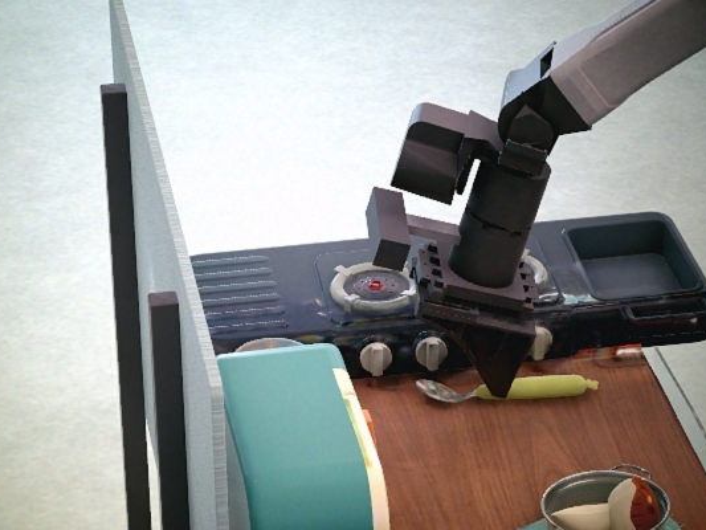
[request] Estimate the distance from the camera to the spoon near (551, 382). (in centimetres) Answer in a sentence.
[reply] I'd say 239 cm.
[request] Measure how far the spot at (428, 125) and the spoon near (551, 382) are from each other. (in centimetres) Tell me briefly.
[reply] roughly 26 cm
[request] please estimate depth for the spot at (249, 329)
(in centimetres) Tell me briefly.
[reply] Roughly 242 cm from the viewpoint.
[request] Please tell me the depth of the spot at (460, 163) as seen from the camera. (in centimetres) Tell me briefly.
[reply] About 228 cm.
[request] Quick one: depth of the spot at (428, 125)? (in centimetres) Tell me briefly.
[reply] Maybe 227 cm.
